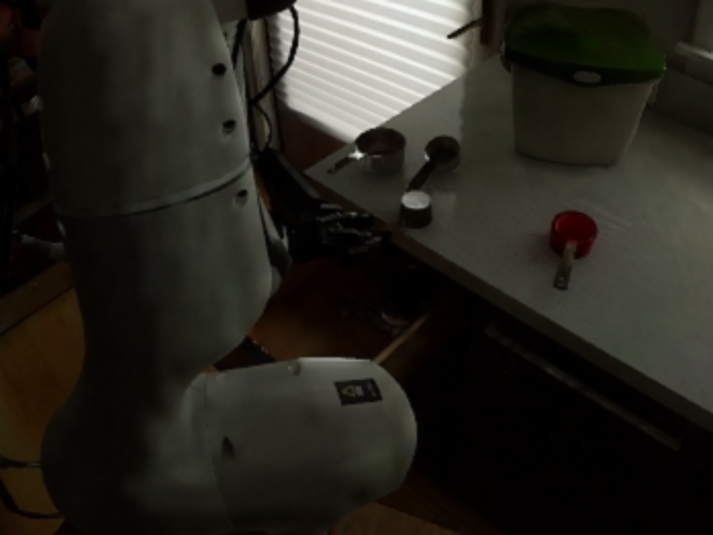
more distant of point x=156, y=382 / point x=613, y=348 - point x=613, y=348
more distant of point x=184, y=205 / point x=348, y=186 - point x=348, y=186
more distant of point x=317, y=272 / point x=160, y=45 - point x=317, y=272
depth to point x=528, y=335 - 87.6 cm
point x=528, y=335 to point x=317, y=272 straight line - 39.7 cm
